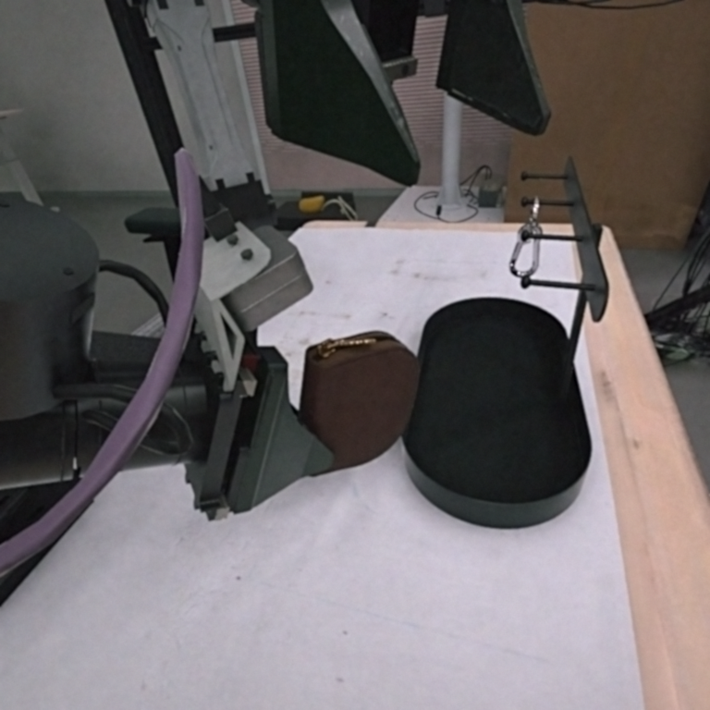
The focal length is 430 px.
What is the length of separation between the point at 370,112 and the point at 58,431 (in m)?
0.19

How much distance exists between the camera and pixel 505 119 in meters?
0.24

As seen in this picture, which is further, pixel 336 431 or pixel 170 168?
pixel 170 168

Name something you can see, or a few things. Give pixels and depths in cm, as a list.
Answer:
- brown leather wallet [350, 417]: 29.7 cm
- black stand [503, 383]: 45.0 cm

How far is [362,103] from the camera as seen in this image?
0.18m

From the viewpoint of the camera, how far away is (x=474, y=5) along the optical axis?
223mm

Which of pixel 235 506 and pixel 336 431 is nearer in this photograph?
pixel 235 506

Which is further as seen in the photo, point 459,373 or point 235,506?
point 459,373

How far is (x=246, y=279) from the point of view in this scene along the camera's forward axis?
7.15 inches

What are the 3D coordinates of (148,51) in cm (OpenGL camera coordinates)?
(-74.4, 109.3, -156.2)

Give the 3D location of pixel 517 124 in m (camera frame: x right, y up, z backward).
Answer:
(0.087, 0.124, -0.234)

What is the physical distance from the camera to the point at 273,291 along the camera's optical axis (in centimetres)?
19.5

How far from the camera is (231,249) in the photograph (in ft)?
0.67

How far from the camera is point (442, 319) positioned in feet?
1.77

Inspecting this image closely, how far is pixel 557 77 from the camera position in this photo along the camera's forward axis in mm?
1722

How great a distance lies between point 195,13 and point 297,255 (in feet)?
1.50

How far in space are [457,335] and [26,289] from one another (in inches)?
17.93

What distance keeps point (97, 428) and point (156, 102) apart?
6.084 ft
